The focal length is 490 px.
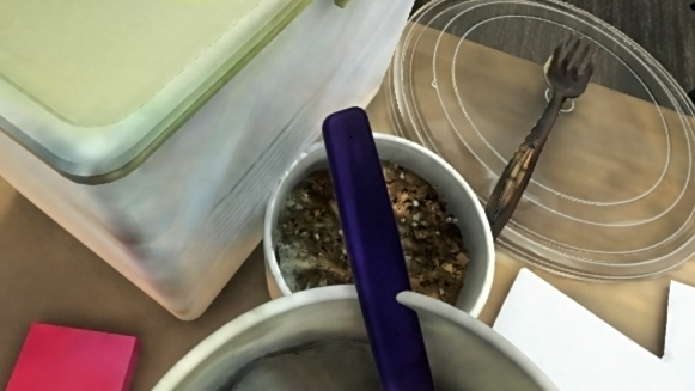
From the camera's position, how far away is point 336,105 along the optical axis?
7.49 inches

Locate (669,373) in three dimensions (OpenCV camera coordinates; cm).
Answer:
(13.1, 6.9, 22.9)

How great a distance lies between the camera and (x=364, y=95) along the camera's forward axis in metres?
0.234

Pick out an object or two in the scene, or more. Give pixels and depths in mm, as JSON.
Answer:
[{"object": "purple knife", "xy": [391, 279], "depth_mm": 106}, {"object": "dark fork", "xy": [510, 181], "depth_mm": 239}]

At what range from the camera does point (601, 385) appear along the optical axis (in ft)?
0.717

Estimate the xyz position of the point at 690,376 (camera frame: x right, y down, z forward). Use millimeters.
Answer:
(140, 70, 229)

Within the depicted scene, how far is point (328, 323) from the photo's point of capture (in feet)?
0.395

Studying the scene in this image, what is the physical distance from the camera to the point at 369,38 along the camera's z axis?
17.0cm

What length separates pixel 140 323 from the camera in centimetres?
20.6

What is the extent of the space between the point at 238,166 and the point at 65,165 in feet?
0.201

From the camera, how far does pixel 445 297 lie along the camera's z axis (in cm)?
19.1

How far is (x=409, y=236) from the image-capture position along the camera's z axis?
0.649 feet
